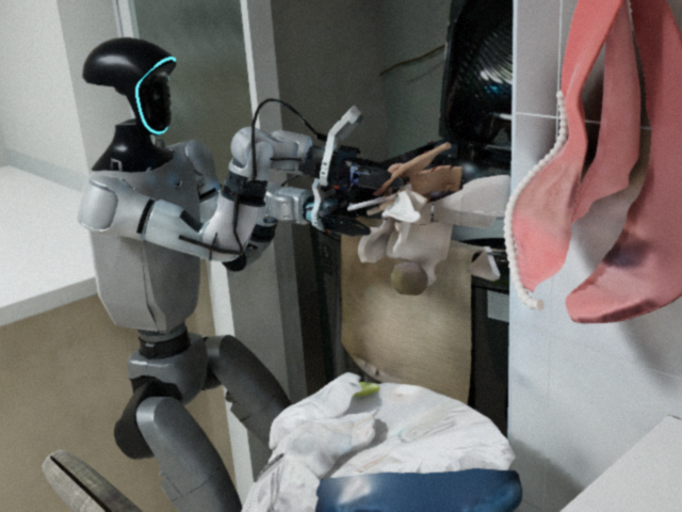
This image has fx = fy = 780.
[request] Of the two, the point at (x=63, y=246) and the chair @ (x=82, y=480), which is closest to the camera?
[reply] The chair @ (x=82, y=480)
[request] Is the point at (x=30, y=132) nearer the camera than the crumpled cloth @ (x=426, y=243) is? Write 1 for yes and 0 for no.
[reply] 0
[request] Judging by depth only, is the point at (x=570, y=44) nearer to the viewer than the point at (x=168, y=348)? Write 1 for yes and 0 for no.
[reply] 1
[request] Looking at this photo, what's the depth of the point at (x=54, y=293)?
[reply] 1.48 m
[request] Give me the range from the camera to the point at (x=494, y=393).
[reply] 1.46 m
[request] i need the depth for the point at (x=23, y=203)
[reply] 2.06 m
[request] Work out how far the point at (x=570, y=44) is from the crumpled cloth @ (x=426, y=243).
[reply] 0.46 m
